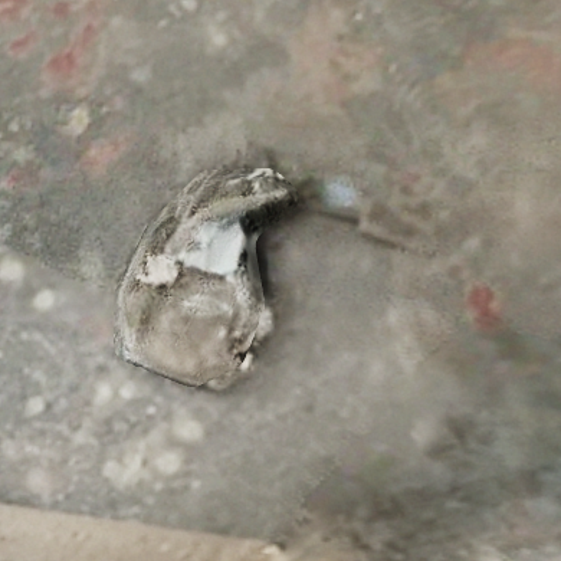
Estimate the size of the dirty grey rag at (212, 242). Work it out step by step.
Physical size ~ 10.6 cm
Opposite edges: (159, 375), (242, 169)
Size in the image = sqrt((242 - 159)**2 + (375 - 169)**2) = 222 px
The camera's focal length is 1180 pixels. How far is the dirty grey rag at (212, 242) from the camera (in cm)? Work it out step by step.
Distance = focal length * physical size / size in the image = 1180 * 10.6 / 222 = 56.3 cm
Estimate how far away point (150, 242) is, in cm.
56.1
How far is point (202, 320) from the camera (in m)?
0.557
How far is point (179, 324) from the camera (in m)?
0.556
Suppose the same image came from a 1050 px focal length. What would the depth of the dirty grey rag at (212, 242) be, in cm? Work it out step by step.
Distance = focal length * physical size / size in the image = 1050 * 10.6 / 222 = 50.1 cm
